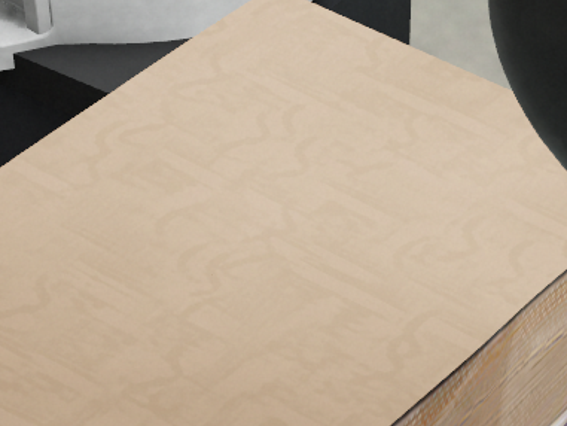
i need the depth for the spot at pixel <374, 79>
Roughly is fine. 96 cm.
Judging from the image, how far is the spot at pixel <560, 358> from the spot at pixel <88, 103>? Roughly is fine. 34 cm.
Estimate how far the spot at pixel <561, 24> lies from the spot at pixel <374, 79> in the physical scene. Roughly is fine. 34 cm.
How far does the camera sit from the spot at pixel <88, 103>? Roughly is fine. 122 cm.
